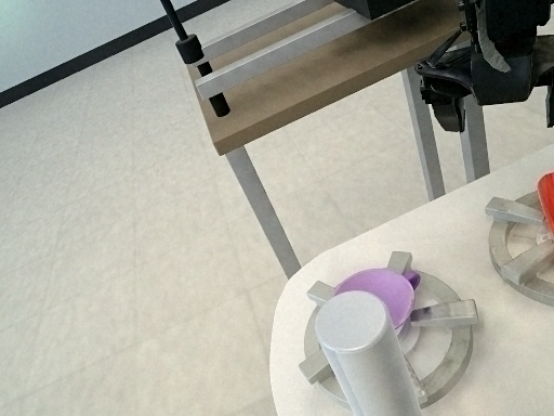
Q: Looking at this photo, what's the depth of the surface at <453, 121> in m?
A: 0.333 m.
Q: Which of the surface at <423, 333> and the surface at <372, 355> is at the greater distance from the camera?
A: The surface at <423, 333>.
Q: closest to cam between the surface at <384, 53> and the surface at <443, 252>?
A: The surface at <443, 252>.
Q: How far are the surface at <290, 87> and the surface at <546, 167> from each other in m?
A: 0.285 m.
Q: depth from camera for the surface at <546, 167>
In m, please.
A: 0.460 m.
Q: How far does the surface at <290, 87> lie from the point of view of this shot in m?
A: 0.570 m.
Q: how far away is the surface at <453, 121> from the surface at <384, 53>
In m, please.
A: 0.243 m.
